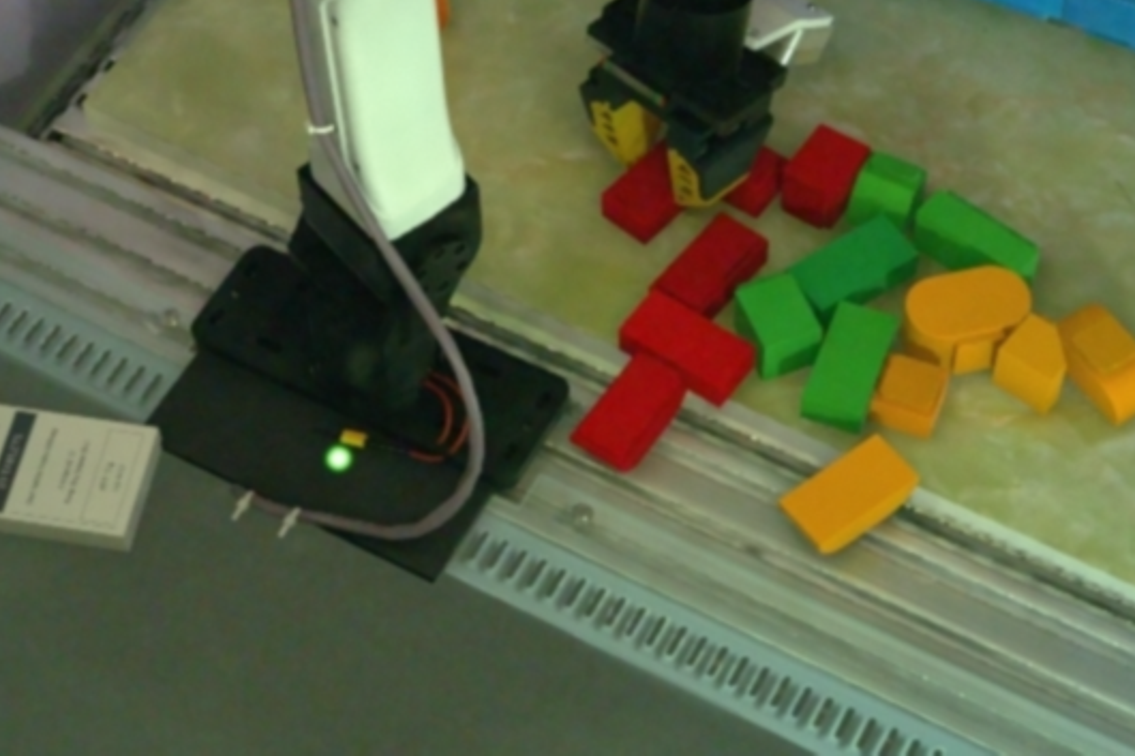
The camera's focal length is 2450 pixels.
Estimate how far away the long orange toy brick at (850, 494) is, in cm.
124.2
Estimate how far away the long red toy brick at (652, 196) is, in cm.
134.9
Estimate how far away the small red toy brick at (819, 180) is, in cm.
133.9
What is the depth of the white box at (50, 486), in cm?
132.2
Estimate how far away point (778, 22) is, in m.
1.28
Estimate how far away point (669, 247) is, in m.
1.33
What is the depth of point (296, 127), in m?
1.40
